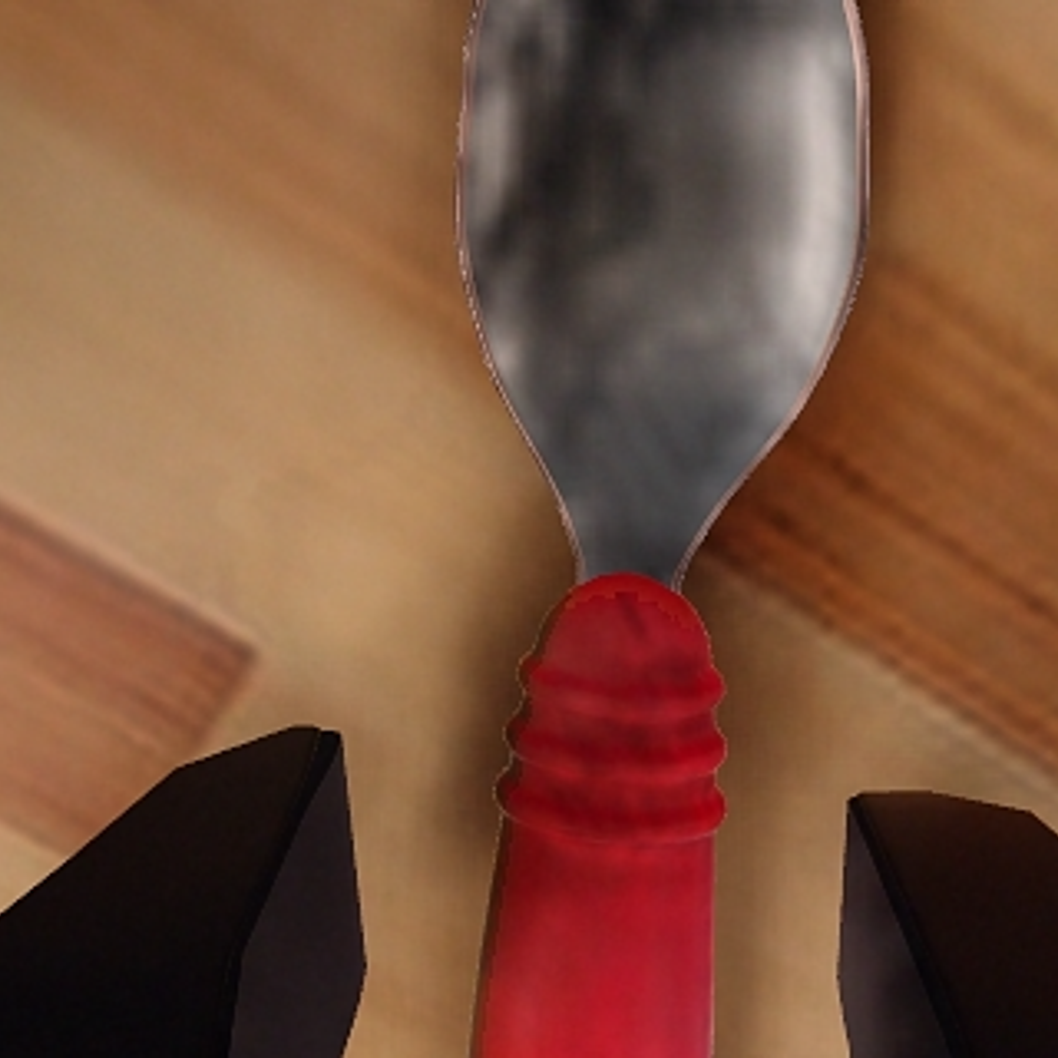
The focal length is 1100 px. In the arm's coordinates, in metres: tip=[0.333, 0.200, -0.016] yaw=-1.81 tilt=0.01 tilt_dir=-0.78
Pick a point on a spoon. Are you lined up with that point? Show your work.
Spoon: pixel (676, 219)
Going straight down, the gripper lands at: (603, 820)
Gap right in the image ≈ 0.006 m
Gap up in the image ≈ 0.051 m
Image right, in the arm's axes = (cos(yaw), sin(yaw)) = (cos(-1.81), sin(-1.81)) = (-0.237, -0.972)
Image up, in the arm's axes = (-sin(yaw), cos(yaw)) = (0.972, -0.237)
Move = gap right * image right + gap up * image up = 0.006 * (-0.237, -0.972) + 0.051 * (0.972, -0.237) = (0.048, -0.018) m
Target = tip + move = (0.333, 0.200) + (0.048, -0.018) = (0.381, 0.182) m
Length of the move = sqrt(0.048^2 + (-0.018)^2) = 0.051 m
Lined up (within 0.02 m)? 0.051 >= 0.02, so no
